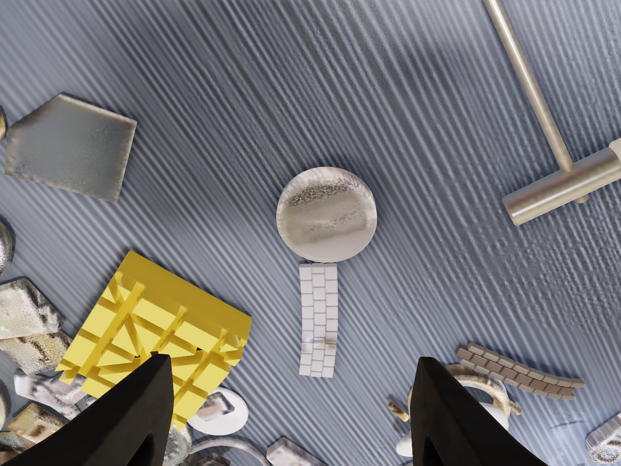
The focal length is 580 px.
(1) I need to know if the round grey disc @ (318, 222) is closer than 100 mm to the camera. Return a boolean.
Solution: false
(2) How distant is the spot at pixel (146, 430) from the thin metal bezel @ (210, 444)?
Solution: 154 mm
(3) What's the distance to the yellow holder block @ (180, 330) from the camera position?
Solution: 193 mm
